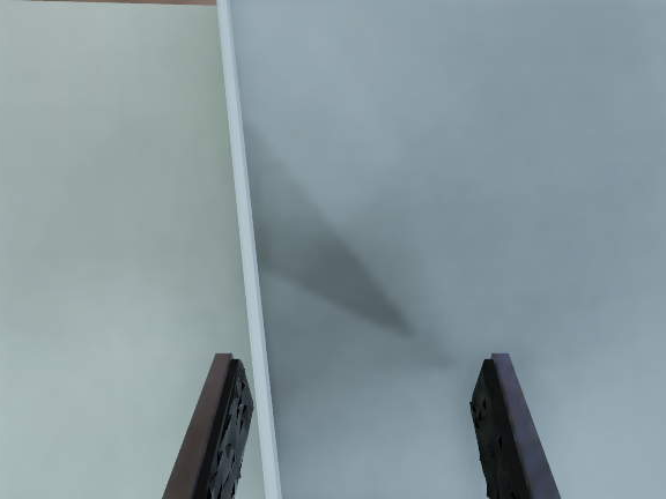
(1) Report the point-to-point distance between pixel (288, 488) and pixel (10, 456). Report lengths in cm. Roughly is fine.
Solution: About 9cm
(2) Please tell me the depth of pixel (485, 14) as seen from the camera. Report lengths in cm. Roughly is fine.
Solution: About 16cm
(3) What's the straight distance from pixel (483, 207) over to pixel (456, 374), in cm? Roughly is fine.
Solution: About 5cm
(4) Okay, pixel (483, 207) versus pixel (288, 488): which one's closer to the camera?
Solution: Pixel (288, 488)
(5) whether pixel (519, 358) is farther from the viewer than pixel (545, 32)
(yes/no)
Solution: No
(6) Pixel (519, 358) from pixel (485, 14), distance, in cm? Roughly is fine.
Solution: About 12cm
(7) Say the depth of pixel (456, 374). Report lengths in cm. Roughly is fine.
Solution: About 13cm
